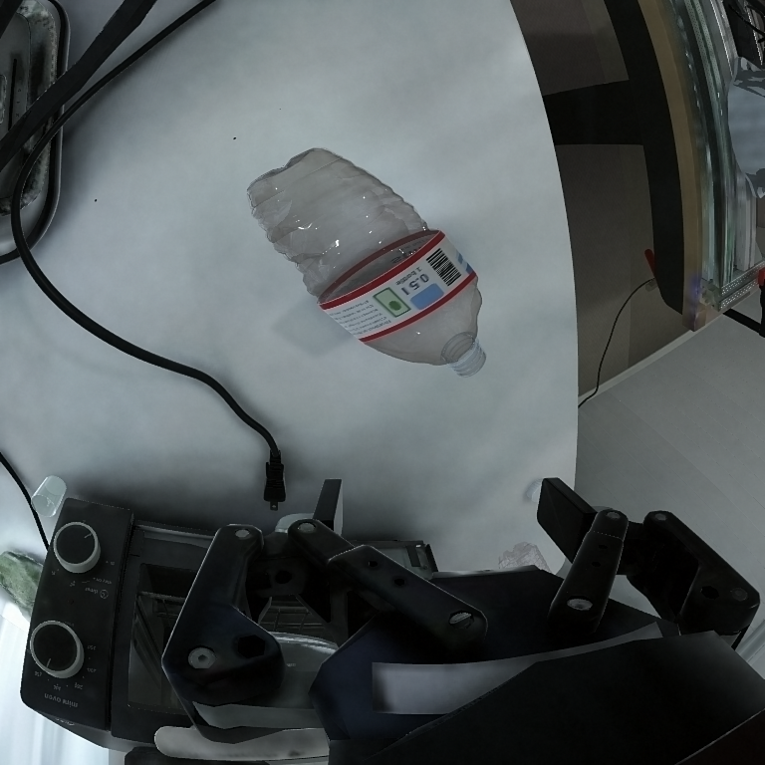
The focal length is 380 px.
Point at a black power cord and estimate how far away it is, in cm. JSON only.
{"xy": [275, 466], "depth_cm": 28.0}
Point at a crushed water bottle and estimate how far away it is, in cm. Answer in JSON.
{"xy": [421, 318], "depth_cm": 21.1}
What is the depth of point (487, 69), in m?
0.183
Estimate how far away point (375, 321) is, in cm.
20.8
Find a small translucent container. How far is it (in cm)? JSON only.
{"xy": [50, 491], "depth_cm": 23.0}
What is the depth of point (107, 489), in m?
0.269
